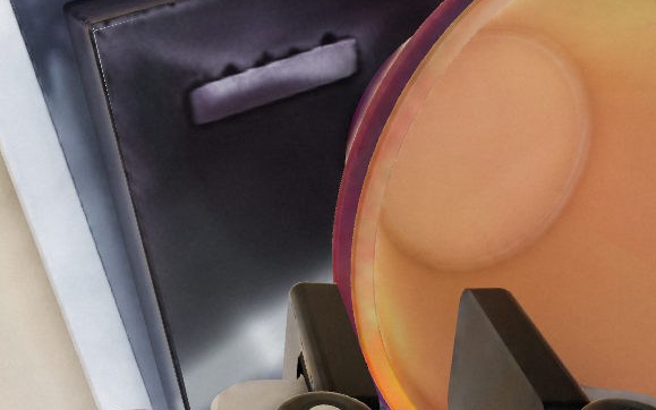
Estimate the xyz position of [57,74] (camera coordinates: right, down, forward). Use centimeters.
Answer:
(-6.6, -3.2, 26.9)

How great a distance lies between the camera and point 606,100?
0.289 m

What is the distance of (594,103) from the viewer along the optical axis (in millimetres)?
291

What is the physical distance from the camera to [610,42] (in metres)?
0.274

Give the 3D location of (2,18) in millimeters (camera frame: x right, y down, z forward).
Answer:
(-77, -44, 260)

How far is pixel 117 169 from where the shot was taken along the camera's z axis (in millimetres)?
263

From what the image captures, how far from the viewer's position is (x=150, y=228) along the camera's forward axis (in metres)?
0.262

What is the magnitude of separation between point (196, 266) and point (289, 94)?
4.7cm

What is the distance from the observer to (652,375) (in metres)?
0.273

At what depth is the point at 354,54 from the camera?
0.269 meters

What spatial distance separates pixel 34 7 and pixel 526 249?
0.138 m

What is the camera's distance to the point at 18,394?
1.025 feet

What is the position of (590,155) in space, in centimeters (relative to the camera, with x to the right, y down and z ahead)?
(6.5, -1.2, 29.6)

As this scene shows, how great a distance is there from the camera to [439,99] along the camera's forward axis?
275mm
